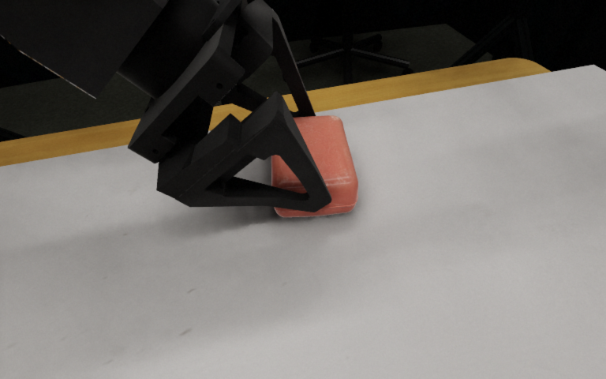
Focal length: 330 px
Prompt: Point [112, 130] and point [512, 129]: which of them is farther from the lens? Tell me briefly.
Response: Point [112, 130] is further.

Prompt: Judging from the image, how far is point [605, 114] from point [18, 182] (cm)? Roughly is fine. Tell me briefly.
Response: Close to 47 centimetres.

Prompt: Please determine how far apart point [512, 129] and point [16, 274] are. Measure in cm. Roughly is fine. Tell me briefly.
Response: About 36 centimetres apart.

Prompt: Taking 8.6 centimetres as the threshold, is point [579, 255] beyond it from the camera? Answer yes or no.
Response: yes

